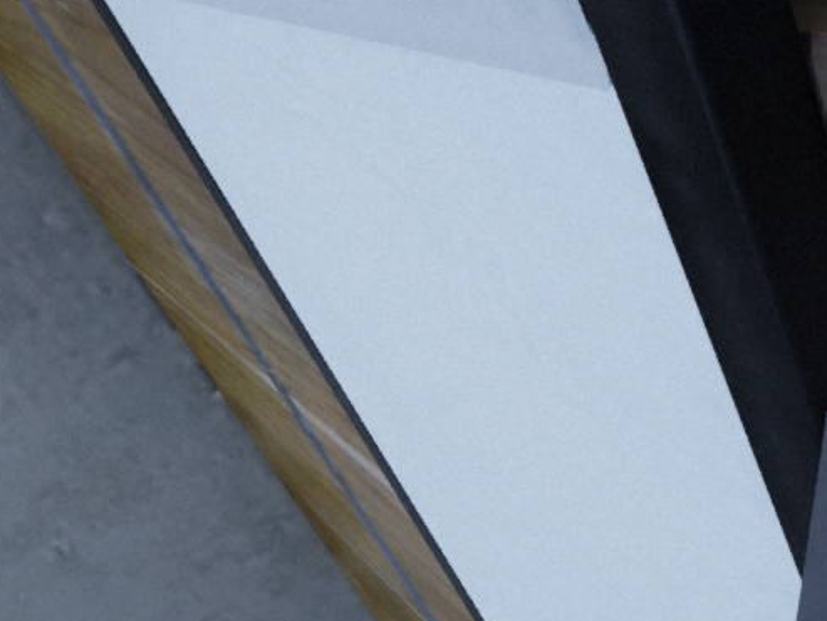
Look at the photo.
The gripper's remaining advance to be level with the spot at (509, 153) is 82 millimeters.
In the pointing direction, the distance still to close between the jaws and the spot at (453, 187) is 104 millimeters.
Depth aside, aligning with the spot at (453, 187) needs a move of 22 millimeters right and 13 millimeters up.
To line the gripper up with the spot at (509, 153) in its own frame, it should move 25 millimeters right and 19 millimeters up.
